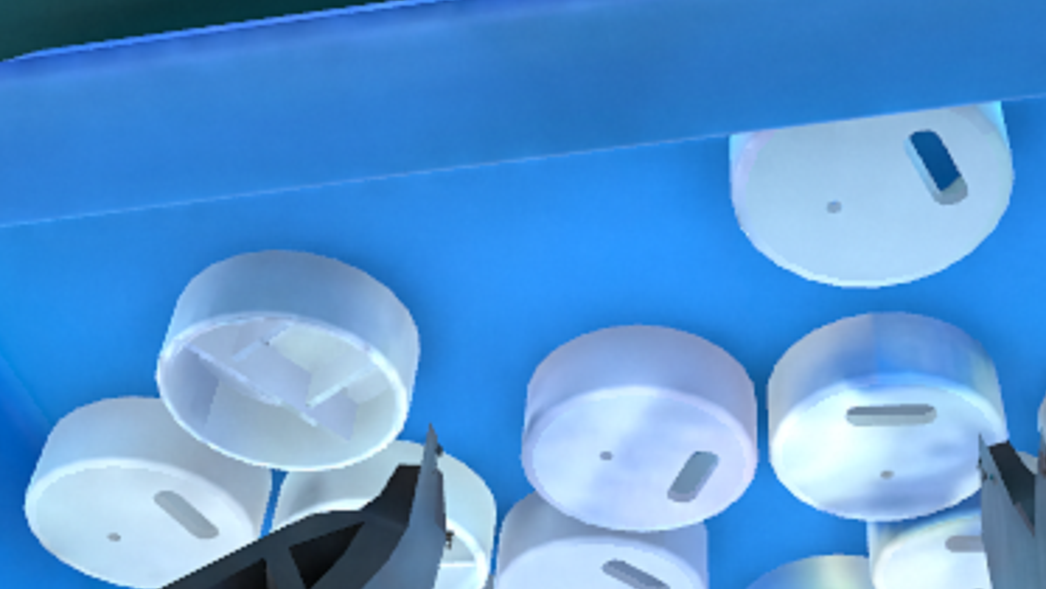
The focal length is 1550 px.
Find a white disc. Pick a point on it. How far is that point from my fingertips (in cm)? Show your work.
Where the fingertips would meet: pixel (709, 378), depth ≈ 9.4 cm
White disc: pixel (887, 374), depth ≈ 14.1 cm
Ahead = object depth − fingertip depth = 14.1 − 9.4 = 4.7 cm
Right of the fingertips ≈ 1.6 cm
Down from the fingertips ≈ 0.5 cm
Total distance = √(ahead² + right² + down²) = √(4.7² + 1.6² + 0.5²) = 5.0 cm
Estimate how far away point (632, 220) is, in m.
0.139
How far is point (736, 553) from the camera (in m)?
0.174
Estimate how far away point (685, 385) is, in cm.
14.4
